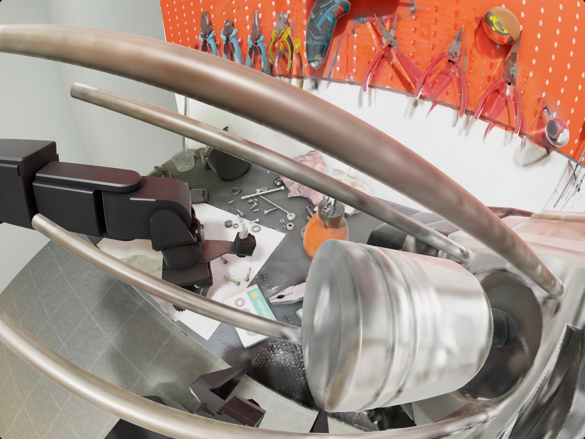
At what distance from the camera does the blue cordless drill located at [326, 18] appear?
0.351 m
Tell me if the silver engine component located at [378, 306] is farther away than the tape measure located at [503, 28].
nope
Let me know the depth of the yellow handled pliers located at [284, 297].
0.415 m
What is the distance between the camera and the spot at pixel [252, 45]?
0.480 m
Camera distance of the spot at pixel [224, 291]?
0.439 m
